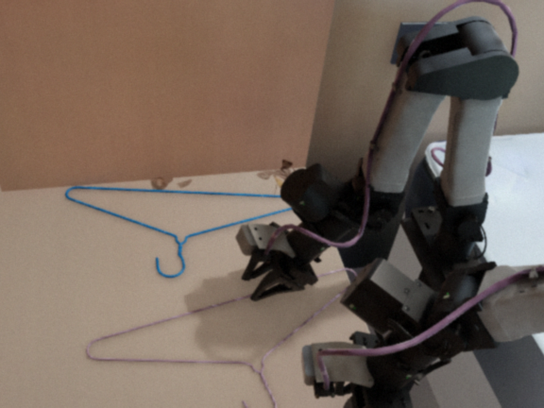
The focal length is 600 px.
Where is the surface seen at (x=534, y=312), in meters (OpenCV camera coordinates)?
(0.240, 0.099, 0.540)

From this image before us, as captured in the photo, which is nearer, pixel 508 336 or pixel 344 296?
pixel 508 336

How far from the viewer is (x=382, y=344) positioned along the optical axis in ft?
2.221

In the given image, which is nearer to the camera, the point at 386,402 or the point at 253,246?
the point at 386,402

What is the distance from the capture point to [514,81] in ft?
2.303

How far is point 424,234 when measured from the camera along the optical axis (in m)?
1.009

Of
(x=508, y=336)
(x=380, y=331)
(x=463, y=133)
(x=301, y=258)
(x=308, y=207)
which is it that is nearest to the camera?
(x=508, y=336)

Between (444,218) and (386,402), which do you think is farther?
(444,218)

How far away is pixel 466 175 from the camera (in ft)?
2.739

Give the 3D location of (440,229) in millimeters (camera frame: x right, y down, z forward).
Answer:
(272, 42, 959)

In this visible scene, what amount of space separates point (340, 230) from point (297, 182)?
0.103m

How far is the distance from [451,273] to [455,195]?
249 mm

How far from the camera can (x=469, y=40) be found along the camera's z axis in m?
0.710

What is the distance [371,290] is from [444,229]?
34.6 cm

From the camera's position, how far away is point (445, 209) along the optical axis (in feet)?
2.888

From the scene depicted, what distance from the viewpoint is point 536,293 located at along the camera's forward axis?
531 mm

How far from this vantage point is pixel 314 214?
2.842 ft

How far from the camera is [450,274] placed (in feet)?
2.080

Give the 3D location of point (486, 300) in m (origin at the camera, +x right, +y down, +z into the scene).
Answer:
(0.204, 0.092, 0.561)

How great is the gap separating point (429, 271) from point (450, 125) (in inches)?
11.40

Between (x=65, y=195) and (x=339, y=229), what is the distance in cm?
50.7

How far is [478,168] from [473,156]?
0.027m

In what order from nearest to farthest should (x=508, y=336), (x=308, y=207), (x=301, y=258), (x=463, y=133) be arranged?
(x=508, y=336), (x=463, y=133), (x=308, y=207), (x=301, y=258)
